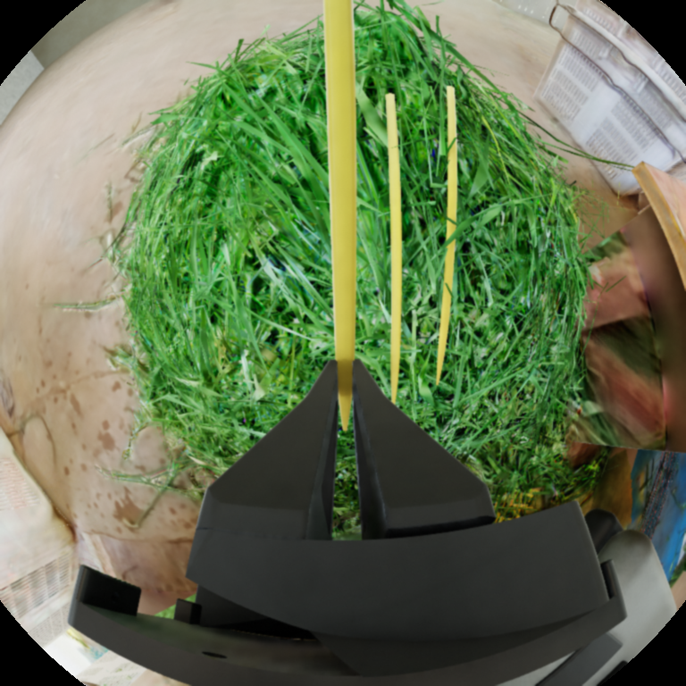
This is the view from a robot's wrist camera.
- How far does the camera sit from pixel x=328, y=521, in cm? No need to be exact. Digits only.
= 8
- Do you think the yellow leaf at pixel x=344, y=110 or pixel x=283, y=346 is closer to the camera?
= yellow leaf at pixel x=344, y=110
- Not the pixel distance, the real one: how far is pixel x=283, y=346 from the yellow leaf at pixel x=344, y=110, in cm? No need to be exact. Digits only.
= 24
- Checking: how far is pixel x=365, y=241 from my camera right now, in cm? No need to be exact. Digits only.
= 21
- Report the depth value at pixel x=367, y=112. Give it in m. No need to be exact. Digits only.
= 0.16
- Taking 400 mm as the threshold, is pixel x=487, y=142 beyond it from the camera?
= No
